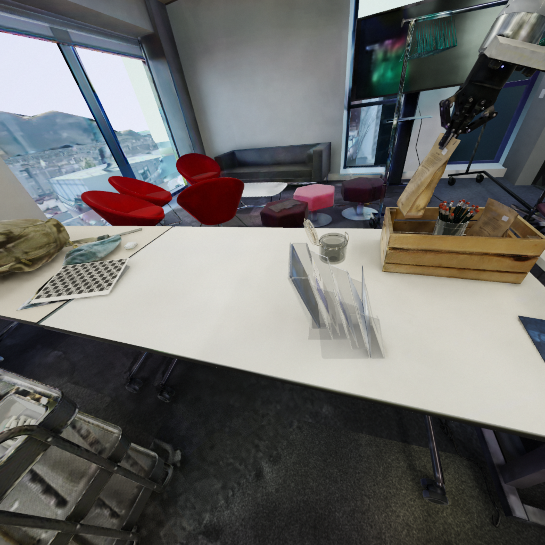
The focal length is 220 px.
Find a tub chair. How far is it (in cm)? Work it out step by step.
Position in the image: (198, 202)
Endpoints: (177, 202), (239, 202)
Size in pixels = 239 - 177 = 62 px
Real size ≈ 62.2 cm
Depth = focal length · real size / size in pixels = 220 · 62.2 / 62 = 220.7 cm
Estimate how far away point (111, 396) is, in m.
1.262
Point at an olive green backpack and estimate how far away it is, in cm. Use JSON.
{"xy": [46, 237], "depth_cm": 101.4}
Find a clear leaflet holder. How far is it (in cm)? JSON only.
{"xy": [343, 337], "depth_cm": 45.1}
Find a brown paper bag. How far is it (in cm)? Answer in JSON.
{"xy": [417, 186], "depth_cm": 60.5}
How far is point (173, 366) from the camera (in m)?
1.219
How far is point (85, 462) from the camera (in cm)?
70.7
